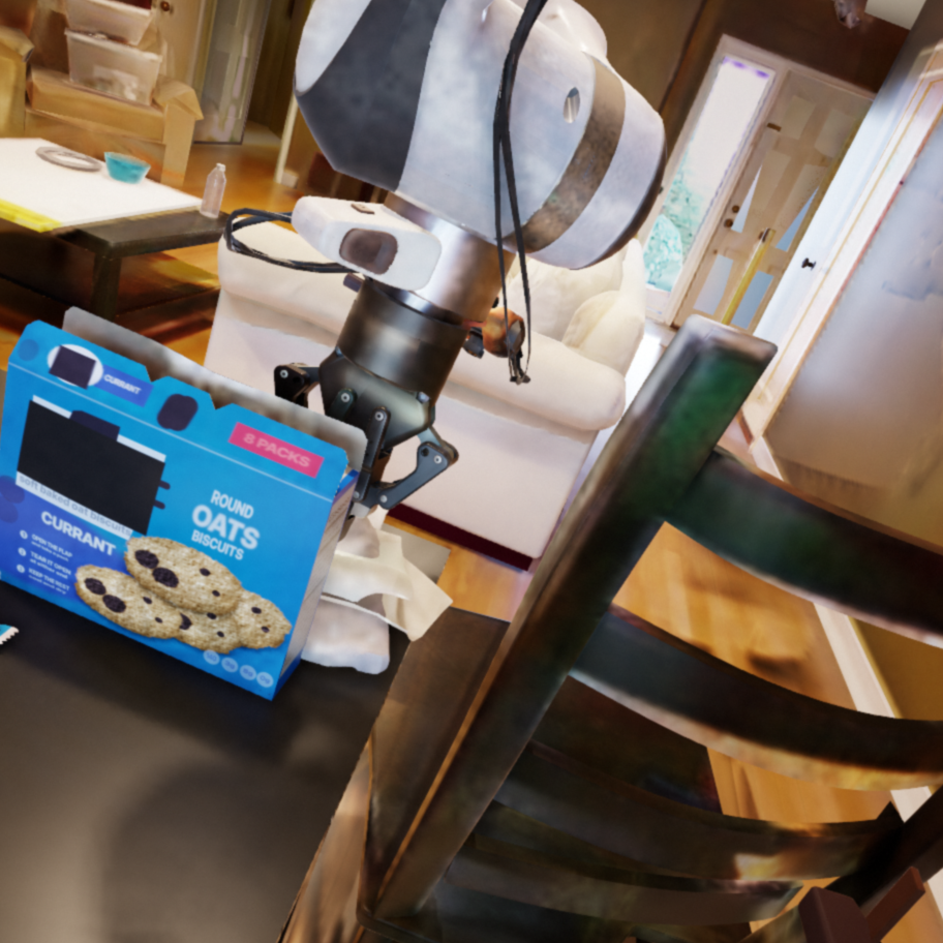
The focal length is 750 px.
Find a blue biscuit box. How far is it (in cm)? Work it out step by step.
Location: (94, 428)
Edges: (1, 429), (328, 570)
Size in the image = sqrt((328 - 1)**2 + (570 - 429)**2) = 356 px
True size ~ 20.2 cm
Depth = focal length * true size / size in the image = 750 * 20.2 / 356 = 42.6 cm
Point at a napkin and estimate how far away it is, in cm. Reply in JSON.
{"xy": [359, 577], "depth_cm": 51.4}
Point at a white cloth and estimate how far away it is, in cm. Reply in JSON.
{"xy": [335, 643], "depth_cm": 48.4}
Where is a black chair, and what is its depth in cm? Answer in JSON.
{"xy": [517, 770], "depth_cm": 53.5}
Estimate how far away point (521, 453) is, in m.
1.969
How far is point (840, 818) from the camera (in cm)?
168.1
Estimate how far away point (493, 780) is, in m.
0.530
